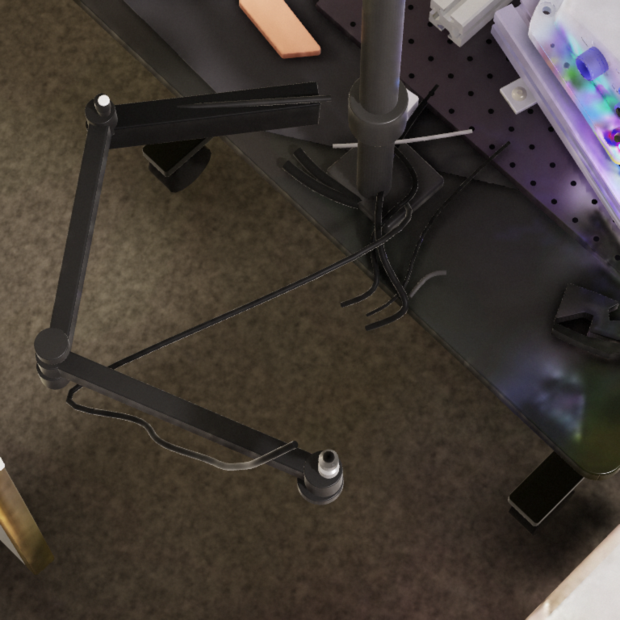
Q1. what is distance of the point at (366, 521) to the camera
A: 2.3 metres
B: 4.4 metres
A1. A: 2.3 metres

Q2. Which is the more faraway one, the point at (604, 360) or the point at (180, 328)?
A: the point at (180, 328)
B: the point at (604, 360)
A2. A: the point at (180, 328)

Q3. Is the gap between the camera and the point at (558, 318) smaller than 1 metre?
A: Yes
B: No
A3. B: No

